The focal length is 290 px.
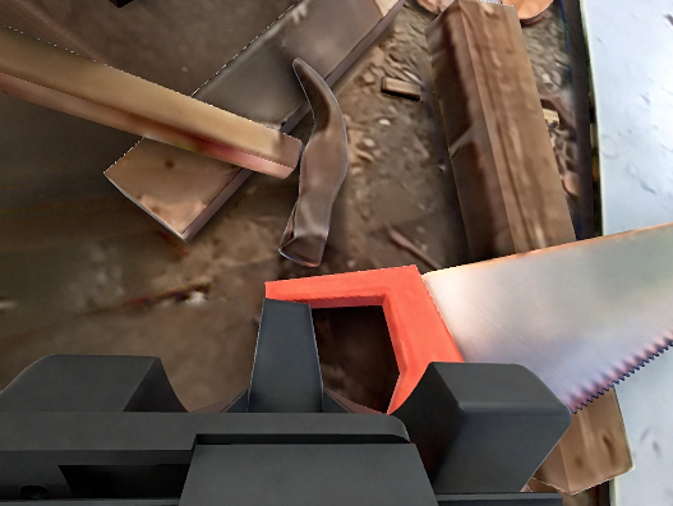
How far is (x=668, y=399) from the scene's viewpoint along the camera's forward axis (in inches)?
10.06

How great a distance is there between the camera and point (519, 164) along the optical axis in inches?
9.17

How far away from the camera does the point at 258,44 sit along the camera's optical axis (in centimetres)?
19.8

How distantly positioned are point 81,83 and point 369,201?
18.6 centimetres

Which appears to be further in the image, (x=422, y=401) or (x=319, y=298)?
(x=319, y=298)

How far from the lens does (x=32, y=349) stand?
0.14 m

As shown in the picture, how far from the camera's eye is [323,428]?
38mm

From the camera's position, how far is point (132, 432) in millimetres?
33

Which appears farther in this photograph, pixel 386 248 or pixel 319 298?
pixel 386 248

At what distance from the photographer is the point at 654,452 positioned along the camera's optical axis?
0.24 meters

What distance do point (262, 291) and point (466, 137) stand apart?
19.5 cm

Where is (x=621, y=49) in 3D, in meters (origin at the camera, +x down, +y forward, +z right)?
(-0.214, 0.359, 0.298)

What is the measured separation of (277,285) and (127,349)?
0.322ft

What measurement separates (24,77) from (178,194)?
0.08m

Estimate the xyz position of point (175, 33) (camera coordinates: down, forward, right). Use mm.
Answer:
(-172, 230, -130)

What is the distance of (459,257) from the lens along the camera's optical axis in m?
0.25

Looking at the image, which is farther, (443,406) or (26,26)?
(26,26)
